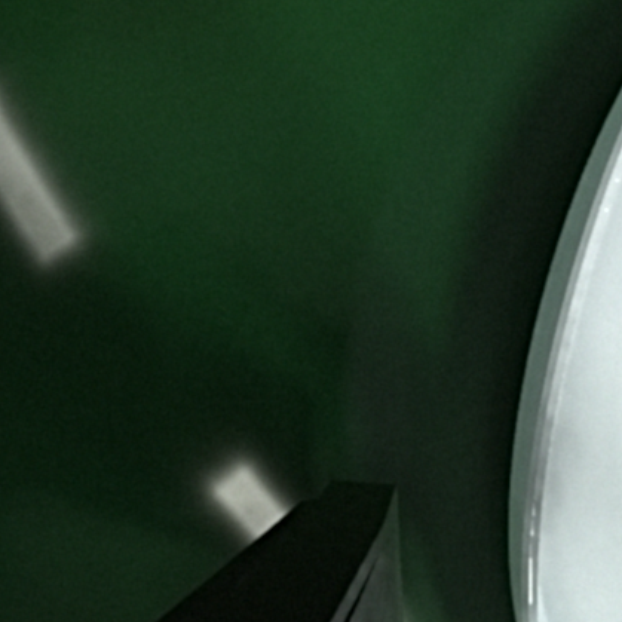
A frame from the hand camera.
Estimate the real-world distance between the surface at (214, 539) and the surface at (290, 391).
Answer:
approx. 2 cm
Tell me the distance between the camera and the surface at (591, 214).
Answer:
approx. 7 cm
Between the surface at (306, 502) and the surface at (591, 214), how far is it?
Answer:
approx. 4 cm
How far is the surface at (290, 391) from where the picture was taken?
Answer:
approx. 8 cm
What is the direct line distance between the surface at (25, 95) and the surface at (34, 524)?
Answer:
approx. 4 cm
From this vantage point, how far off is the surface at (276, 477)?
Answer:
approx. 9 cm
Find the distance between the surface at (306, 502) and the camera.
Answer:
approx. 8 cm
